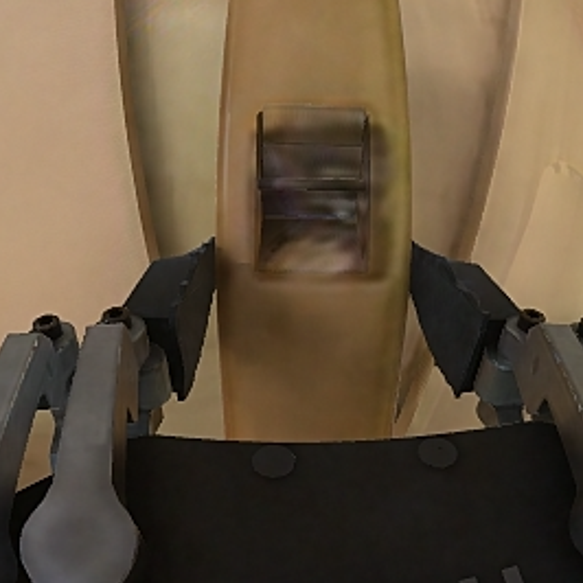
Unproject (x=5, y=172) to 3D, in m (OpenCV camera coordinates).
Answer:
(-0.160, -0.061, 0.181)

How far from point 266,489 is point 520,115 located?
0.223 m

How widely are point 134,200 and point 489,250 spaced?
18.1 cm

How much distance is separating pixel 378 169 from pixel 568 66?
7.36 inches

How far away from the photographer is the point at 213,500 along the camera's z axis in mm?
39

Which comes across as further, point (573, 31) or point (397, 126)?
point (573, 31)

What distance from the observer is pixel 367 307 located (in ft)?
0.375

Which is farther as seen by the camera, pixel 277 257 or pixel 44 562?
pixel 277 257

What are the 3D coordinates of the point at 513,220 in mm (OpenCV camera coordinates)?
(118, -35, 191)

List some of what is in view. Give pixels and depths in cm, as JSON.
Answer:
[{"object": "wooden hand plane", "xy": [279, 132], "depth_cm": 10.8}]

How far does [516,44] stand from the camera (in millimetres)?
177

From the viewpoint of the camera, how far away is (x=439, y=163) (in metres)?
0.204

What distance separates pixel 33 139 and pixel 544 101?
286mm

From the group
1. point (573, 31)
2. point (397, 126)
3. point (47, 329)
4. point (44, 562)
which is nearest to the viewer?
point (44, 562)

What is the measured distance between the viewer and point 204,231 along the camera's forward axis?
20.7 cm

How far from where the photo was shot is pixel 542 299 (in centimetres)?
19.8

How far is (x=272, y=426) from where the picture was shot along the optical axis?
121 mm

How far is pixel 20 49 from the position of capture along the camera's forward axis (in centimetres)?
17.0
